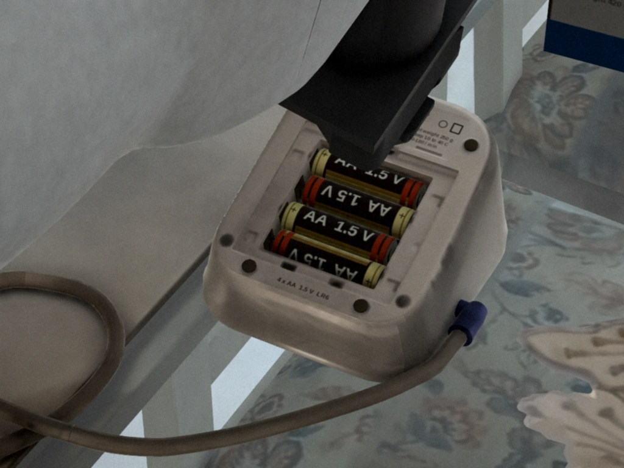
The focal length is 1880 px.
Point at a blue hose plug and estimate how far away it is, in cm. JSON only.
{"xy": [468, 319], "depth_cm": 78.7}
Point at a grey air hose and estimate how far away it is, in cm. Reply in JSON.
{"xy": [60, 421], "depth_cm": 73.3}
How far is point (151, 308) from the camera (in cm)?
81.2
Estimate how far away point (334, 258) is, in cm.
78.3
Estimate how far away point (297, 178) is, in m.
0.805
